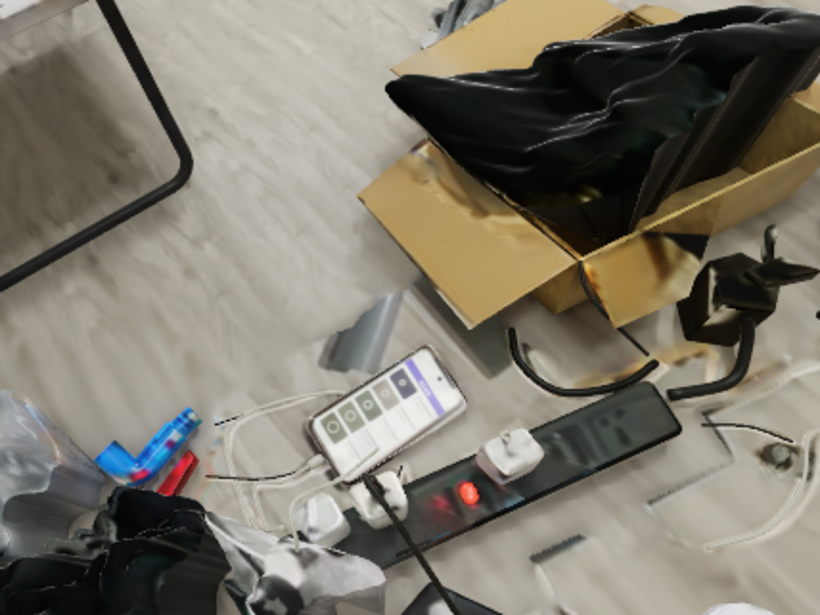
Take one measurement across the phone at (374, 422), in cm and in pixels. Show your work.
Actual span ≈ 14.9 cm
Opposite edges: (324, 454), (450, 375)
Apparent span = sqrt((450 - 324)^2 + (454 - 375)^2) = 149 px
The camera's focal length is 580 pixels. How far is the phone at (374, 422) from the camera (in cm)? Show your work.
Distance from the camera = focal length * actual span / apparent span = 580 * 14.9 / 149 = 58.0 cm
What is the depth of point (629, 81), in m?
0.55
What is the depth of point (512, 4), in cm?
71.0
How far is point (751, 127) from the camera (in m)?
0.63
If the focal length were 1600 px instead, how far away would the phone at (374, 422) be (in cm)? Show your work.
Distance from the camera = focal length * actual span / apparent span = 1600 * 14.9 / 149 = 160.0 cm
